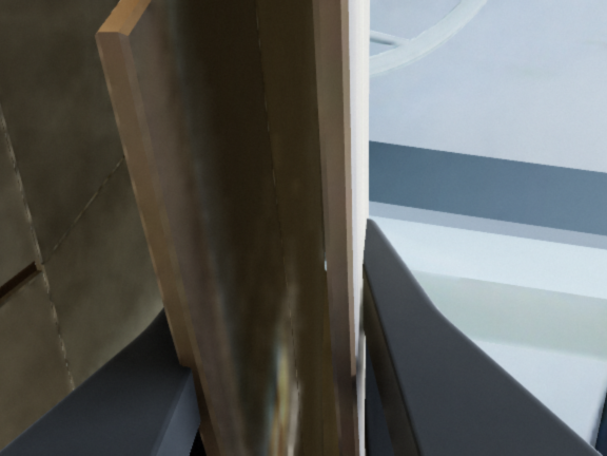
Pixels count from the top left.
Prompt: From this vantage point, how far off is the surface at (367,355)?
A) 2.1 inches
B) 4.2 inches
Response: B) 4.2 inches

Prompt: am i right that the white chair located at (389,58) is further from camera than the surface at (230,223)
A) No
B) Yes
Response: B) Yes

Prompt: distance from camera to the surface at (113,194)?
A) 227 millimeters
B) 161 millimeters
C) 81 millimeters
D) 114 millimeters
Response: A) 227 millimeters

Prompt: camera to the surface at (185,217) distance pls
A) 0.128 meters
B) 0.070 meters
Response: B) 0.070 meters

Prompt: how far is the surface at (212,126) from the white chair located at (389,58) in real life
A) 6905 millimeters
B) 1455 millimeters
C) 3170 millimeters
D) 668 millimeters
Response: D) 668 millimeters

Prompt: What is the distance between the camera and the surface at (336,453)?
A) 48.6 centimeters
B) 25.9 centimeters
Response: B) 25.9 centimeters

